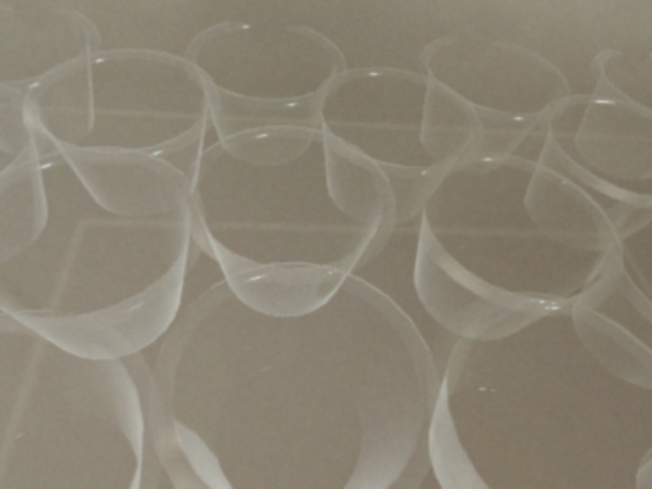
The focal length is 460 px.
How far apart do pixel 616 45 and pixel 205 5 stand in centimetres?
13.5

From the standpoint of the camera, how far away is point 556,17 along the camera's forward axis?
0.491 feet

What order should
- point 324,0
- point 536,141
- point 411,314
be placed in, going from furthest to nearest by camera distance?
point 536,141, point 324,0, point 411,314

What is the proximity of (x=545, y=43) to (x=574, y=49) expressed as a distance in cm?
1.1

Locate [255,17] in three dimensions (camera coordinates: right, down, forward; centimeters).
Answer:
(-2.2, -6.9, 14.1)

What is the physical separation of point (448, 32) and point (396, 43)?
17 millimetres

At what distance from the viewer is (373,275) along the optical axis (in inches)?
4.86

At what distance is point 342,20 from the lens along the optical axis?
14.4 cm

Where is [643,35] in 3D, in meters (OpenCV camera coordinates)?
(0.105, -0.069, 0.157)

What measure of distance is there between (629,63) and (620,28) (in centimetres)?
1.6

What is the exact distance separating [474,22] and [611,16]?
0.044 metres

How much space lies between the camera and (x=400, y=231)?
13.5 centimetres

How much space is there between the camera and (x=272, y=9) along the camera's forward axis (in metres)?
0.140

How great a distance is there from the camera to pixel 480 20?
148 millimetres

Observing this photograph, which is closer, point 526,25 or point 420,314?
point 420,314

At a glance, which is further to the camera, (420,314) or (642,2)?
(642,2)

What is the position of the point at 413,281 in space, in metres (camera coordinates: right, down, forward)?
(0.023, 0.010, 0.124)

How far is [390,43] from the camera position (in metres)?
0.151

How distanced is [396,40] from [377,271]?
78 millimetres

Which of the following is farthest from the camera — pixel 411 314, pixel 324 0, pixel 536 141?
pixel 536 141

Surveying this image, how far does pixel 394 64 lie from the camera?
0.515ft

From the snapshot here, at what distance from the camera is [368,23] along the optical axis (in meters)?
0.146

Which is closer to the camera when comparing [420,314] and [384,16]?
[420,314]
